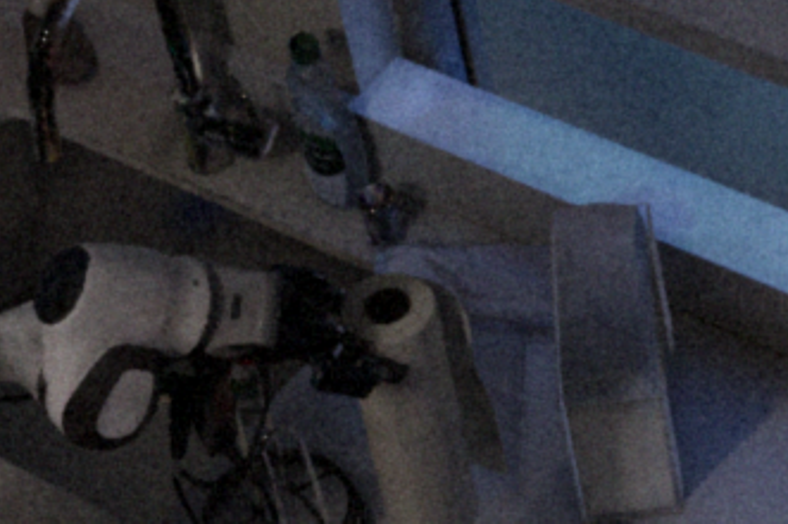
Q: Does the clear dish soap bottle fit in 3 centimetres of space side to side?
A: No.
Q: Tell me the distance from the camera to the chrome tap at column 208, row 158. Spell it out.
A: Four hundred twenty centimetres.
Q: Which of the clear dish soap bottle or the white paper towel roll at column 424, row 410 is the shorter distance from the camera?
A: The white paper towel roll.
